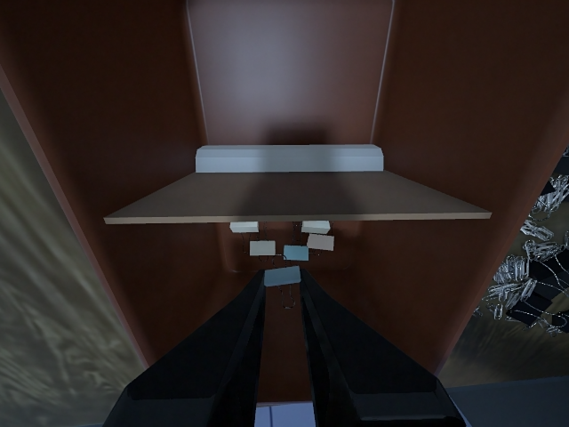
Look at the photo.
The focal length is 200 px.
(1) Depth ordering question: the surface at (248, 422) in front of the black binder clip at (523, 309) relative to the camera?
Solution: yes
(2) Tell which is farther away: the white binder clip at (261, 248) or the surface at (172, 100).
Solution: the white binder clip at (261, 248)
(3) I'd like the distance from the camera to the pale binder clip at (318, 239). Round it.
Solution: 16cm
(4) The surface at (508, 64) or the light blue binder clip at (270, 276), farther from camera?
Solution: the light blue binder clip at (270, 276)
(5) Let me know whether the surface at (146, 383) is farther from the camera than 2cm.
Solution: yes
